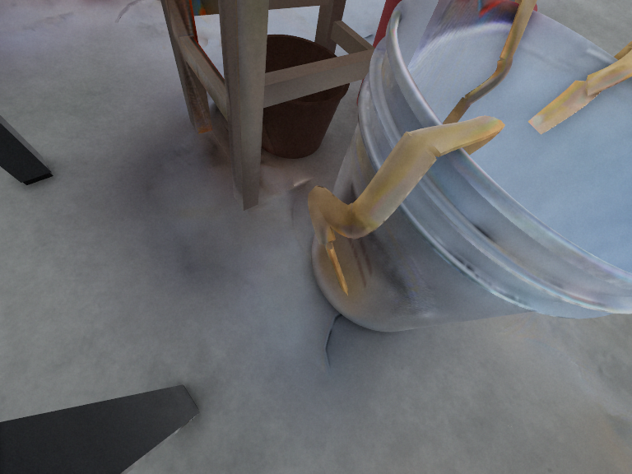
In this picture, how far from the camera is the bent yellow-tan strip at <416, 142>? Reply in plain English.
Maybe 12.3 cm.
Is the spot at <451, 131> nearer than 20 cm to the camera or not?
Yes
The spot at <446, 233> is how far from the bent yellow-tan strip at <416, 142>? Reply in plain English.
approx 7.5 cm
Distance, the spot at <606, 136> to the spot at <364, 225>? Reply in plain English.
Around 33.3 cm, point to point.
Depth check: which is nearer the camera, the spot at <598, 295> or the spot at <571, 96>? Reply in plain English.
Looks like the spot at <598, 295>.
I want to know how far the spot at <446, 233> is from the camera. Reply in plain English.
Roughly 17.1 cm from the viewpoint.
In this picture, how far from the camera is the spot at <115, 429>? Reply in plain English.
Approximately 15.7 cm.
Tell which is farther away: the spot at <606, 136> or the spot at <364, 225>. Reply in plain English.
It would be the spot at <606, 136>.
